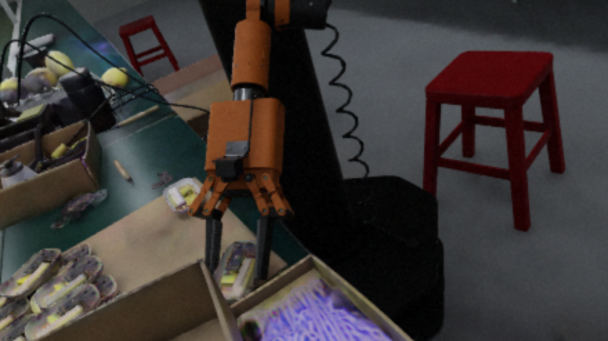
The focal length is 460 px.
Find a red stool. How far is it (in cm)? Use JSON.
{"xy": [531, 69], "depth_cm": 133.2}
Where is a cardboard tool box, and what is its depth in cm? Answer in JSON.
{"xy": [0, 213], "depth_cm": 80.1}
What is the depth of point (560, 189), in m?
1.542
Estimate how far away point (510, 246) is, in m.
1.412
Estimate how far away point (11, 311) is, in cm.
59.0
